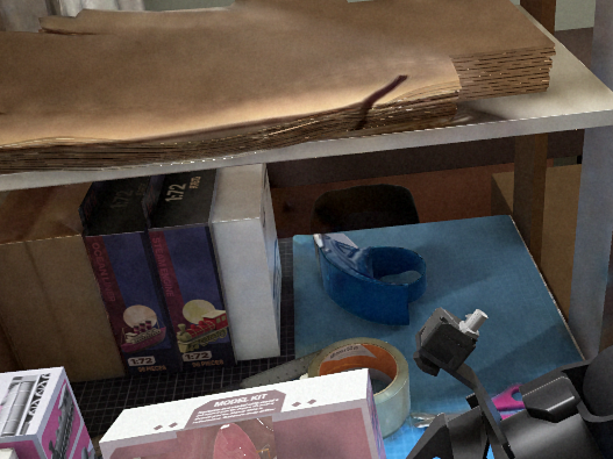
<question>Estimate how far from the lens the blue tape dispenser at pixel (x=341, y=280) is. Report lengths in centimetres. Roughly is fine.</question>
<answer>About 84cm from the camera.</answer>
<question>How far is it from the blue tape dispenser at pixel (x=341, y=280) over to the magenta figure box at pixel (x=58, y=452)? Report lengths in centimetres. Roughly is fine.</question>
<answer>approx 40cm</answer>
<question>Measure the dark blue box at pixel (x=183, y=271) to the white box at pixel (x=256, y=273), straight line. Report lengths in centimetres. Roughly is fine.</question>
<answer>That's roughly 7cm.</answer>
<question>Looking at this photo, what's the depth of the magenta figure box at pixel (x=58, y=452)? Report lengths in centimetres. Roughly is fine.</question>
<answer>Somewhere near 51cm.</answer>
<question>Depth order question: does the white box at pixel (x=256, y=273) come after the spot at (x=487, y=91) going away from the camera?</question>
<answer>Yes.</answer>
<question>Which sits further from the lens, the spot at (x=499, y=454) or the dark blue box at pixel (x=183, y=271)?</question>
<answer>The dark blue box at pixel (x=183, y=271) is further.</answer>
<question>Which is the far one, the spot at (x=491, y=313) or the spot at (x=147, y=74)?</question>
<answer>Looks like the spot at (x=491, y=313).</answer>
